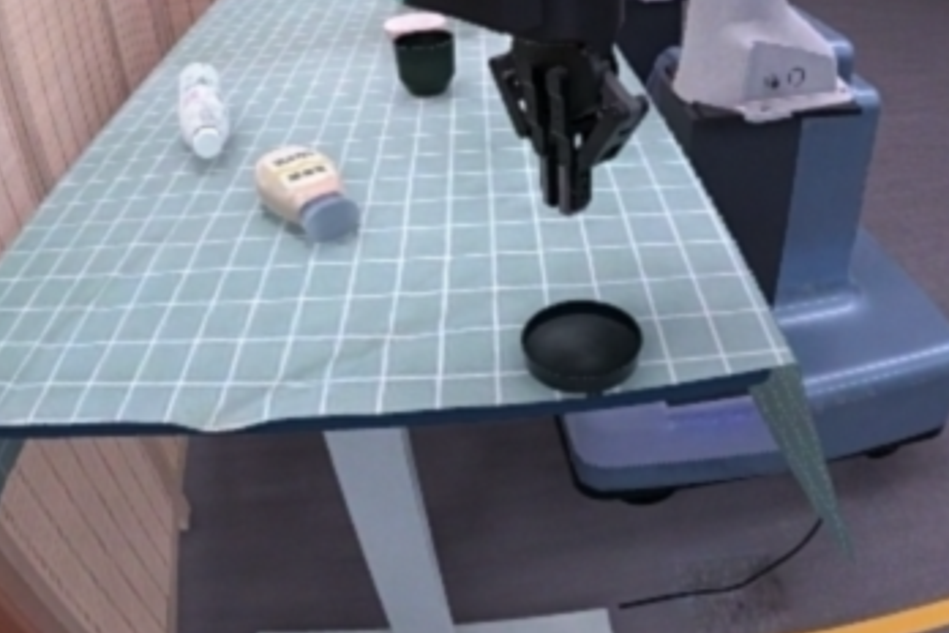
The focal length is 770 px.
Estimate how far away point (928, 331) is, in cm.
120.6
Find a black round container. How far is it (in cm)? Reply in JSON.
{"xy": [429, 50], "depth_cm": 88.5}
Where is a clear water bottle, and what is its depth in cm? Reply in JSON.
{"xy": [197, 107], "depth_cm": 79.6}
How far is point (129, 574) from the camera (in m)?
0.920
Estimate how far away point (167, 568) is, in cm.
108.3
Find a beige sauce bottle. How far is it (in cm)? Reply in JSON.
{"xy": [293, 186], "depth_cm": 67.2}
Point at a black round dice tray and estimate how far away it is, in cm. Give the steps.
Location: (571, 331)
Edge pixels: (521, 347), (640, 347)
Apparent size = 640 − 521 = 119 px
True size ≈ 8.3 cm
Distance from the camera = focal length × true size / apparent size = 770 × 8.3 / 119 = 53.7 cm
